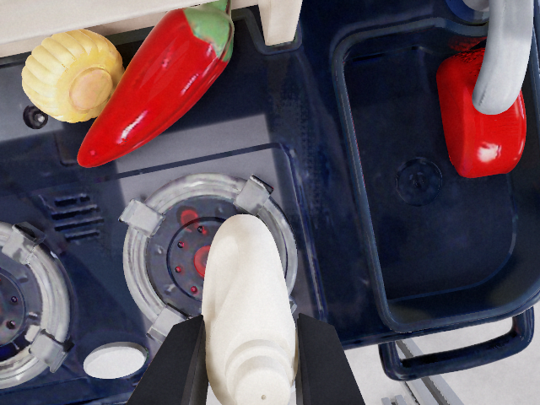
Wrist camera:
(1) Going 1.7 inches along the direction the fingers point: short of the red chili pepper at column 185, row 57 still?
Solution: yes
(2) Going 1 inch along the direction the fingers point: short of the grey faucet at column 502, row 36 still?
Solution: yes
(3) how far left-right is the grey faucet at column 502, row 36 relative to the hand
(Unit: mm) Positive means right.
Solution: +91
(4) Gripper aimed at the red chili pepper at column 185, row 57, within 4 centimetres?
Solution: no
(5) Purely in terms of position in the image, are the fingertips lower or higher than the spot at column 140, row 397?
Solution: higher
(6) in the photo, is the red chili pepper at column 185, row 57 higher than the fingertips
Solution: yes
